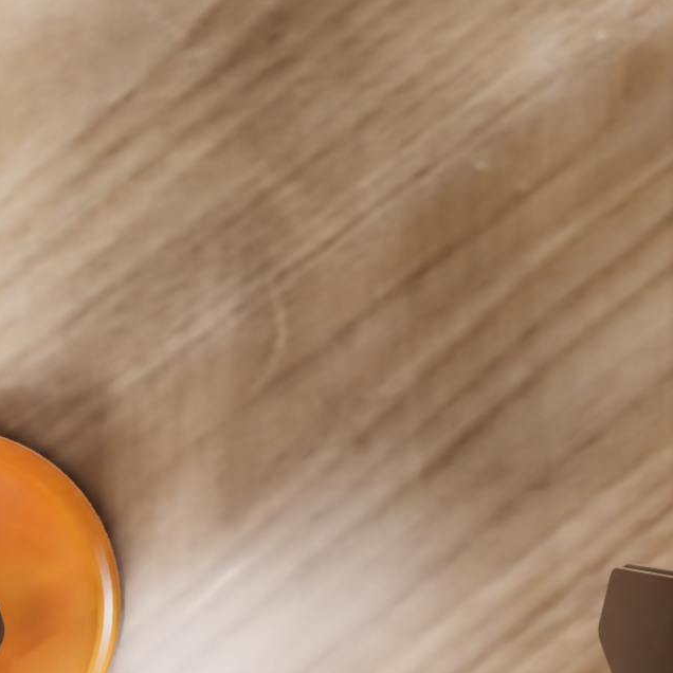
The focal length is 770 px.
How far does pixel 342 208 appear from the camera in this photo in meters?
0.142

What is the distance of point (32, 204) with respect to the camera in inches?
5.55

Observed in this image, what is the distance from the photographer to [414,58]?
0.144 m

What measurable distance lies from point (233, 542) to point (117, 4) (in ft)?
0.331

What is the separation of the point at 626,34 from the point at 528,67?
2.0 centimetres

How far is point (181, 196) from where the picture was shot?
14.1 cm

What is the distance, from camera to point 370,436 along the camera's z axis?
0.139m

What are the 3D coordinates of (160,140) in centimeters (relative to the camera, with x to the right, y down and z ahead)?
(-3.2, -3.6, 14.2)

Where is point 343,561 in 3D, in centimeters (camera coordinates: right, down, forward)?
(0.1, 4.0, 13.7)

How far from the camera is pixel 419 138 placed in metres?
0.143

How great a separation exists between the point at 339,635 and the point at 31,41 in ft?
0.399

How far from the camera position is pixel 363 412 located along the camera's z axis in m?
0.139

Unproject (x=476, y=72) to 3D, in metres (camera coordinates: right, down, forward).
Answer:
(0.026, -0.049, 0.144)

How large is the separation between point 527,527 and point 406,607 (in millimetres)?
26

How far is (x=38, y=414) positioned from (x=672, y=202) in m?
0.121

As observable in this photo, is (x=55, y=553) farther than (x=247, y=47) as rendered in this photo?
No

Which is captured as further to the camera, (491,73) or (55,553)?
(491,73)

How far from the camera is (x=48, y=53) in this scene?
0.469 ft

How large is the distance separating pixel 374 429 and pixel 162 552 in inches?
1.71

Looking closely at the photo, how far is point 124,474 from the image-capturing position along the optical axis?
138 millimetres
